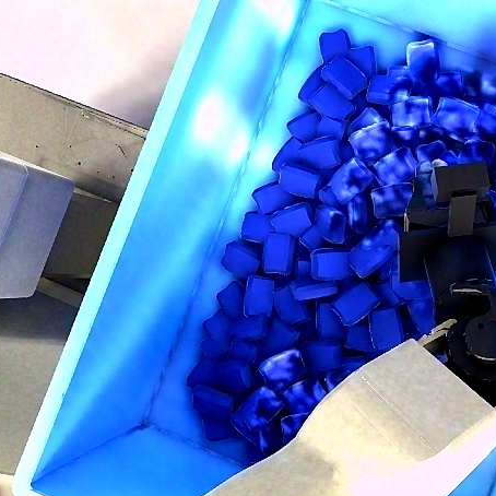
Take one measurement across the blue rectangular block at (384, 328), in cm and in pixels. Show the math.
Physical span: about 3.4 cm
Opposite edges: (370, 331), (402, 325)
Span in pixels = sqrt((402 - 370)^2 + (331 - 325)^2) = 33 px
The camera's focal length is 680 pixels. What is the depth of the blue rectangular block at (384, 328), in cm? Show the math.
Depth = focal length * physical span / span in pixels = 680 * 3.4 / 33 = 70.1 cm
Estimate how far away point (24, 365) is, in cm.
84.6
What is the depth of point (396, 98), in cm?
73.6
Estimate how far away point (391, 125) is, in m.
0.749
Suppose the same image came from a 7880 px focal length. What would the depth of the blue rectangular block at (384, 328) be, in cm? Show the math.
Depth = focal length * physical span / span in pixels = 7880 * 3.4 / 33 = 811.9 cm
